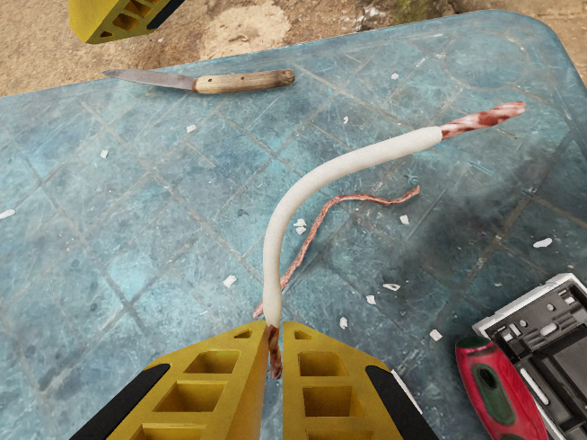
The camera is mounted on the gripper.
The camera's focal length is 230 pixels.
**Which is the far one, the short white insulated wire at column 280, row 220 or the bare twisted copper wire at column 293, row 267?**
the bare twisted copper wire

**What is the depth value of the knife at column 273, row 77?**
22.5 centimeters

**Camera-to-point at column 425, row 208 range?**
18.2 centimeters

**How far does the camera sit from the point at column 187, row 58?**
138.0 centimeters

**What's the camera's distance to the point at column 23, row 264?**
22.0 centimeters

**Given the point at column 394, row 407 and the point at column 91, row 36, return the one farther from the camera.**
the point at column 91, row 36

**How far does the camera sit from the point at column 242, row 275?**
18.8 centimeters

